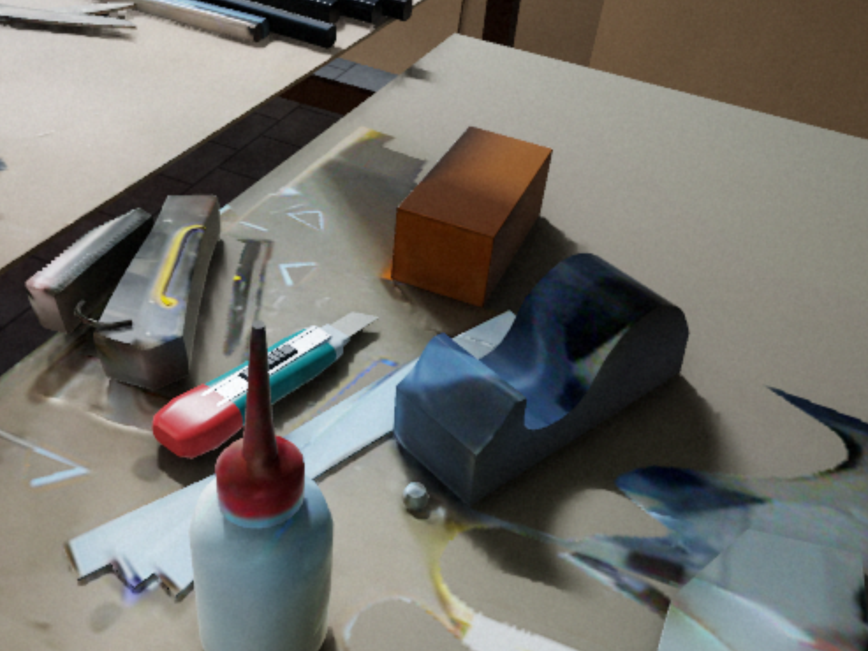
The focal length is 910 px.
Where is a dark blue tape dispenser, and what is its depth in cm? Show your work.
Location: (613, 342)
Edges: (407, 450), (654, 292)
Apparent size = √((654 − 407)² + (450 − 292)²) = 293 px
Physical size ≈ 15.8 cm
Distance from the camera = focal length × physical size ÷ apparent size = 910 × 15.8 ÷ 293 = 49.1 cm
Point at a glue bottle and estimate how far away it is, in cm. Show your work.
Location: (247, 590)
Edges: (194, 578), (330, 576)
Apparent size = √((330 − 194)² + (578 − 576)²) = 136 px
Physical size ≈ 5.0 cm
Distance from the camera = focal length × physical size ÷ apparent size = 910 × 5.0 ÷ 136 = 33.5 cm
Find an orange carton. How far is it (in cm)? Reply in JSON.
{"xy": [474, 227], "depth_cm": 55.8}
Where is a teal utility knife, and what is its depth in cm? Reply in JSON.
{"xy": [205, 421], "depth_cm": 45.0}
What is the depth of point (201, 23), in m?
0.774
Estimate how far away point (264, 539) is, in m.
0.322
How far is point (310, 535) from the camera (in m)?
0.330
